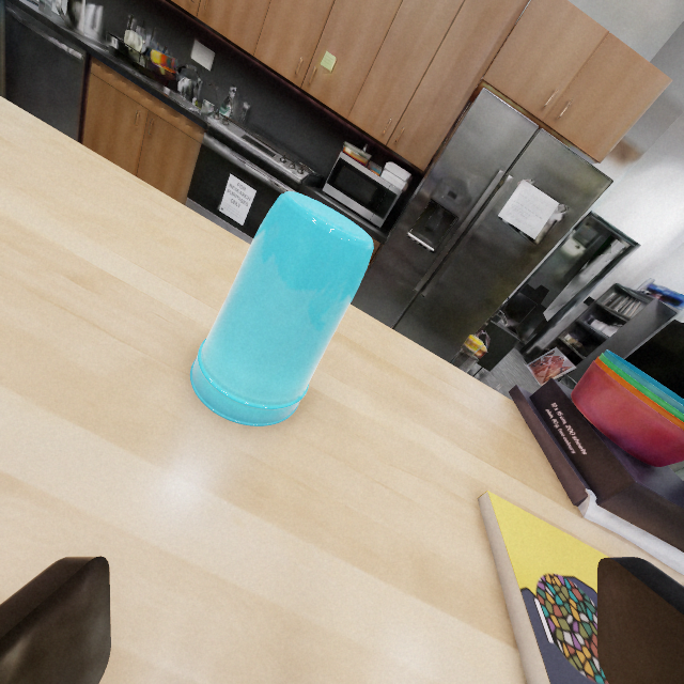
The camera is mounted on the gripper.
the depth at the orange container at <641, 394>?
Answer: 28.6 cm
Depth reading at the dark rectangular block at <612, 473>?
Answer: 27.7 cm
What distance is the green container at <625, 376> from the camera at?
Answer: 30.0 cm
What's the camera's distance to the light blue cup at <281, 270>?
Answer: 13.6 cm
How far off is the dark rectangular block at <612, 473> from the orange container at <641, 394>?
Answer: 8.0 cm
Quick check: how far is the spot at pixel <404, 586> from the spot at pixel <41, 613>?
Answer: 15.3 cm
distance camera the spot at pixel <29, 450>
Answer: 11.7 cm
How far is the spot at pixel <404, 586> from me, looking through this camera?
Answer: 14.9 cm
